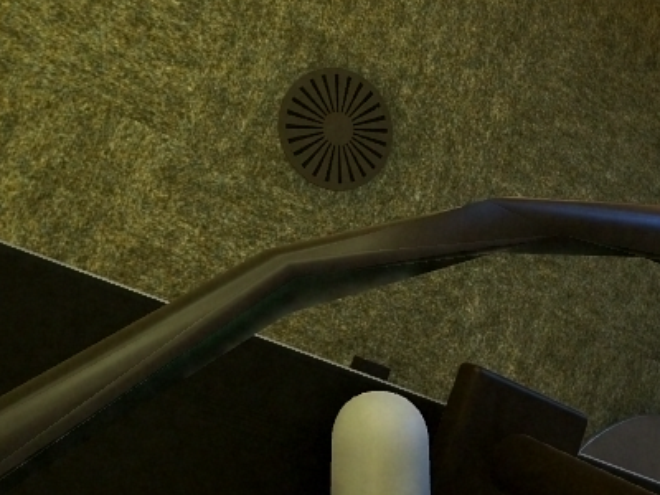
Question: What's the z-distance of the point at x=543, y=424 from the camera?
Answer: about 21.7 cm

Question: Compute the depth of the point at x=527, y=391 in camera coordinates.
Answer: about 21.4 cm

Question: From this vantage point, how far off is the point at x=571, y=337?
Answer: about 121.0 cm

